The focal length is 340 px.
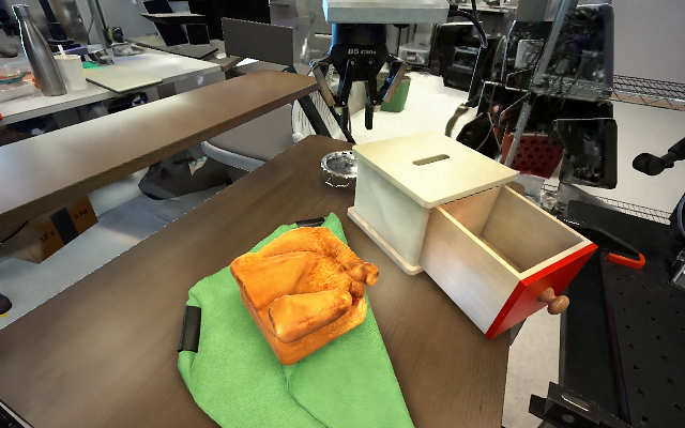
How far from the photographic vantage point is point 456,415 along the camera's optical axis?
287 mm

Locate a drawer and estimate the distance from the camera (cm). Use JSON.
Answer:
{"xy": [463, 256], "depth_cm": 34.9}

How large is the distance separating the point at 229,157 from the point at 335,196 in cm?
79.0

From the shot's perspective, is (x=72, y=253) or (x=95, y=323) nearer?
(x=95, y=323)

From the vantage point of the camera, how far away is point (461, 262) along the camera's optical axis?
0.354m

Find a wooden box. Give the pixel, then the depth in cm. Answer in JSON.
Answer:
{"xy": [434, 168], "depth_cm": 41.4}

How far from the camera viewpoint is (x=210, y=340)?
0.328m

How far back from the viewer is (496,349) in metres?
0.341

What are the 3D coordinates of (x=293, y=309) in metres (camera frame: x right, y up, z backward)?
(-0.040, -0.078, -0.280)

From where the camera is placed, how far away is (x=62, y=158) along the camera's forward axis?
14.53 inches

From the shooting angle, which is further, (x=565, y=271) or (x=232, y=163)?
(x=232, y=163)

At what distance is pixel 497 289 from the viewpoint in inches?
12.70

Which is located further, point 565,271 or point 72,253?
point 72,253

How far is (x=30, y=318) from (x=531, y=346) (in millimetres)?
1318

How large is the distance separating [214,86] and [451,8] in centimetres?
42.3

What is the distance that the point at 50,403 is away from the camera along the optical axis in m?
0.280

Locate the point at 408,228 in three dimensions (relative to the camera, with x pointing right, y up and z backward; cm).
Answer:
(7.7, -1.7, -40.4)

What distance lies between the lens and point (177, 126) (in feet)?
1.494

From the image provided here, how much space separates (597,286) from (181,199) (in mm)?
1774
